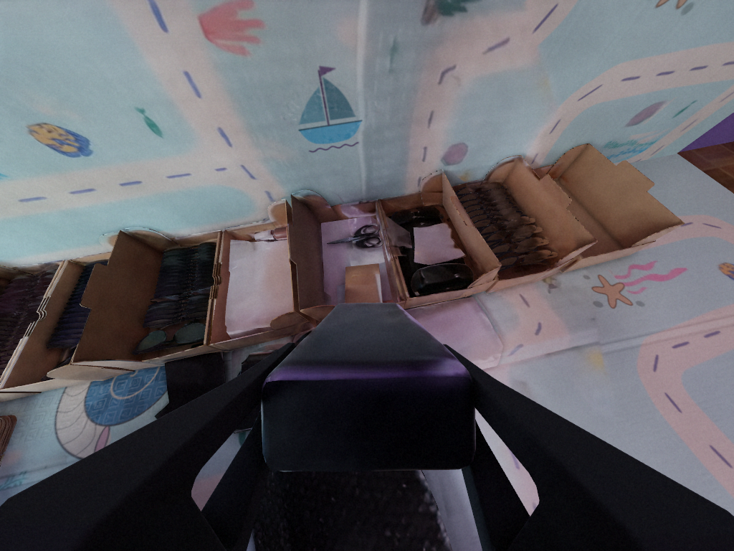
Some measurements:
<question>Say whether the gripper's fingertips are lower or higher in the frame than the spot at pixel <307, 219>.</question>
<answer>Lower.</answer>
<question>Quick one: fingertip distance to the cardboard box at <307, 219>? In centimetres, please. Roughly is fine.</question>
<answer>43 centimetres.</answer>
